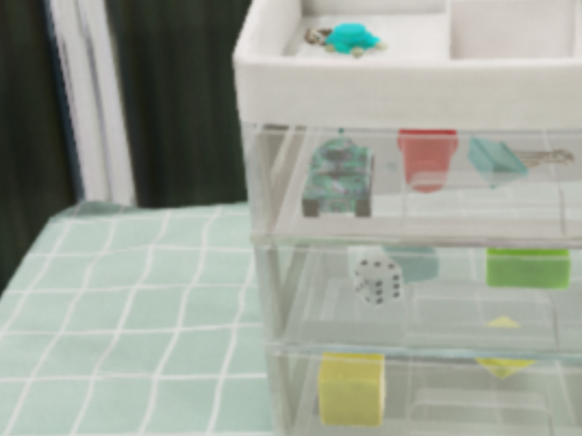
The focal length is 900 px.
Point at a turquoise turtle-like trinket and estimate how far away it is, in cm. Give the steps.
Location: (355, 42)
Edge pixels: (304, 40), (382, 40)
Size in the image = 382 - 304 = 78 px
True size: about 4.2 cm
Distance = focal length * true size / size in the image = 900 * 4.2 / 78 = 48.5 cm
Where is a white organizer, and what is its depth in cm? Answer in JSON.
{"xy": [485, 3], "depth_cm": 41.2}
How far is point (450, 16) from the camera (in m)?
0.42
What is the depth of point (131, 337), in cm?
55.2
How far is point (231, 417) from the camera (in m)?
0.48
